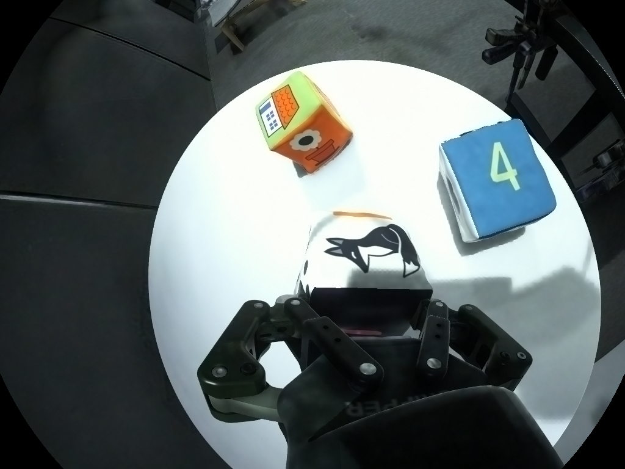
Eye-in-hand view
In this photo, of the patterned toy cube at pixel <489, 202> and the multicoloured toy cube at pixel <294, 122>, the one closer to the camera is the patterned toy cube.
Seen from the camera, pixel <576, 275> lies at a depth of 13.2 centimetres.
Pixel <258, 215> has a depth from the camera of 35.1 centimetres.
The depth of pixel <365, 247> minus the depth of pixel <257, 314> comes out to 4.4 centimetres.
The depth at pixel <324, 162> is 28.8 centimetres.
